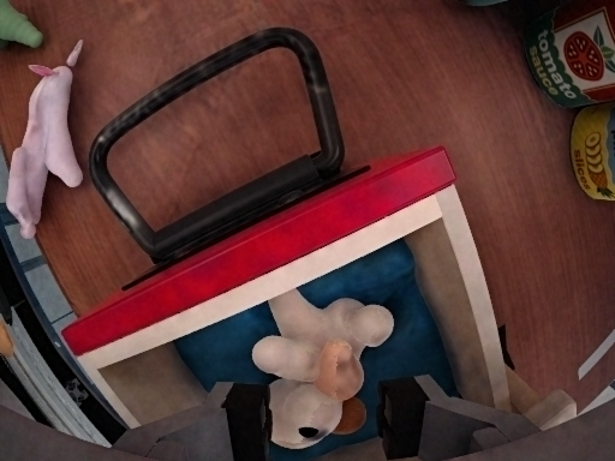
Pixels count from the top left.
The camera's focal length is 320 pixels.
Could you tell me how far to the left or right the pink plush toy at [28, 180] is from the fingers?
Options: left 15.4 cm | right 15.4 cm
left 15.4 cm
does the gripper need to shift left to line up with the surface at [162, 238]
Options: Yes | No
Yes
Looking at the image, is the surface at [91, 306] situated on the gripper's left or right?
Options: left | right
left
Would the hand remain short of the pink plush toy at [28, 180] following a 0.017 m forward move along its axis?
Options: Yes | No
Yes
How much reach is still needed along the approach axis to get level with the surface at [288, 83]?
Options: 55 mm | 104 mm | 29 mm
55 mm
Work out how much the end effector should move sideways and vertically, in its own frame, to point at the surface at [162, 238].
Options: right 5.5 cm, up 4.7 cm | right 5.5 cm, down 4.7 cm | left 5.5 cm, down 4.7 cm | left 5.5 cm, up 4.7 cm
left 5.5 cm, up 4.7 cm
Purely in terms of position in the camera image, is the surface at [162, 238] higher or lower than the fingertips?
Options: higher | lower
higher
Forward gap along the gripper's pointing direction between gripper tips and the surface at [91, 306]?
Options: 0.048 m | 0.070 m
0.070 m
